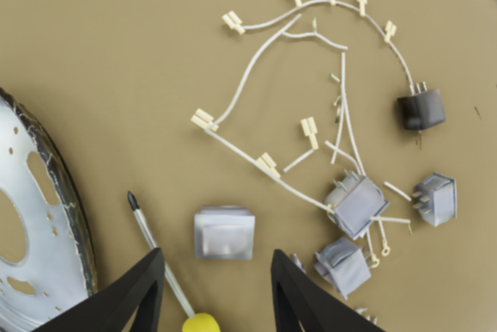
Q1. Depth of the white wires at pixel column 197, row 120 from the viewer? Reply in plain English.
A1. The distance from the camera to the white wires at pixel column 197, row 120 comes out to 11.8 cm.

Q2. Check whether the width of the grey block at pixel column 234, row 236 is under 6.1 cm. (yes/no)
A2. yes

Q3. Length of the straight line joining the black switch at pixel column 427, row 112 and the white wires at pixel column 197, row 120? Reply in plain English.
A3. A string stretched from the black switch at pixel column 427, row 112 to the white wires at pixel column 197, row 120 would measure 13.6 cm.

